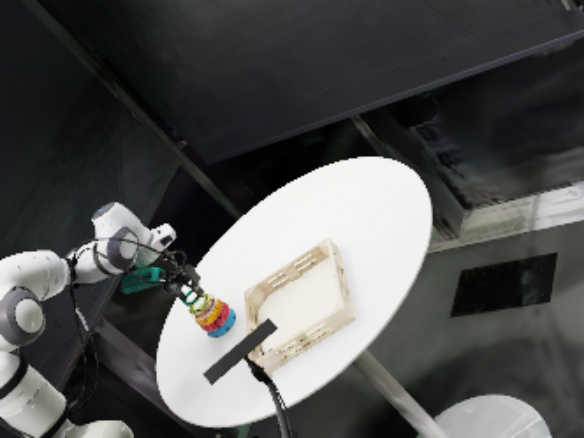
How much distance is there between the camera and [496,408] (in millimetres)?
3081

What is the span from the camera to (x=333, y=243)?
93.19 inches

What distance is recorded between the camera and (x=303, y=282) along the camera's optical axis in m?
2.391

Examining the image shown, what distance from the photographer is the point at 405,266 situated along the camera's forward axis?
217.0 cm

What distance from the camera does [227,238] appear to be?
111.06 inches

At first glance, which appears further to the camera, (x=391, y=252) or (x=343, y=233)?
(x=343, y=233)

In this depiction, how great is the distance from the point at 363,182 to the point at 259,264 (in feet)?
1.252

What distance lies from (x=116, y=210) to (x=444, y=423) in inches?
61.27

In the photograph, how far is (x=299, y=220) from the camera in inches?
103.32

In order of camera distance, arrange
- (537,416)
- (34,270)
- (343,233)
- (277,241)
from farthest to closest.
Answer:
(537,416)
(277,241)
(343,233)
(34,270)

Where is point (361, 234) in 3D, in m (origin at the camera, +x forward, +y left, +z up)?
(2.379, -0.185, -0.042)

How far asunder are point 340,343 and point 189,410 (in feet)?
1.531

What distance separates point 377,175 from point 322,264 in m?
0.327

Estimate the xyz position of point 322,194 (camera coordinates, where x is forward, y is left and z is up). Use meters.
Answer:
(2.647, -0.091, 0.072)

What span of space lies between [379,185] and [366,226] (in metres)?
0.155

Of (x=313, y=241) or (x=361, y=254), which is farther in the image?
(x=313, y=241)

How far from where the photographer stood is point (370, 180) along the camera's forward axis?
8.327ft

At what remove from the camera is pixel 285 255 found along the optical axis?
2540 mm

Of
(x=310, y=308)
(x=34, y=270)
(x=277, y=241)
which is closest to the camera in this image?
(x=34, y=270)

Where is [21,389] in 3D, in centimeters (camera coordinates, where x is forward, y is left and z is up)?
(183.1, 53.9, -34.1)

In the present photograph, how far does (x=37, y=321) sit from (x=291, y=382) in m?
0.616

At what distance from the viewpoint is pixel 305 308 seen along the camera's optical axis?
2.304 meters

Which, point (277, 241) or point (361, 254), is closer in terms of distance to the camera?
point (361, 254)
